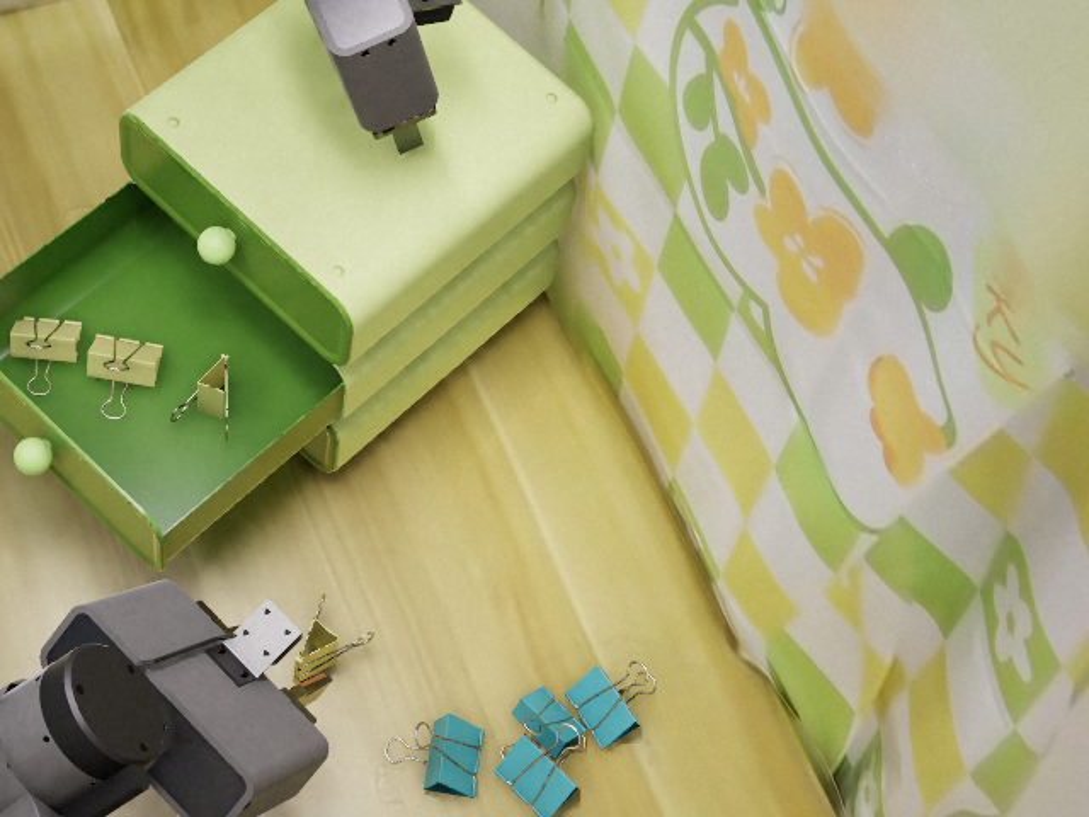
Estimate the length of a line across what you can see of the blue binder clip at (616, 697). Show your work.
Real size: about 4.8 cm
Edge pixels: (595, 666), (637, 728)
Size in the image = sqrt((637 - 595)^2 + (728 - 666)^2) = 75 px
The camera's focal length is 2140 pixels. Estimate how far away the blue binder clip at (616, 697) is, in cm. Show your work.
Distance from the camera = focal length * real size / size in the image = 2140 * 4.8 / 75 = 137.0 cm
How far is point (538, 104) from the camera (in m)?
1.277
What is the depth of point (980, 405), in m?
0.988
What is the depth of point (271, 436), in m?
1.307
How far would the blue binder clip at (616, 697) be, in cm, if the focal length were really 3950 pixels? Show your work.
Distance from the camera = focal length * real size / size in the image = 3950 * 4.8 / 75 = 252.8 cm
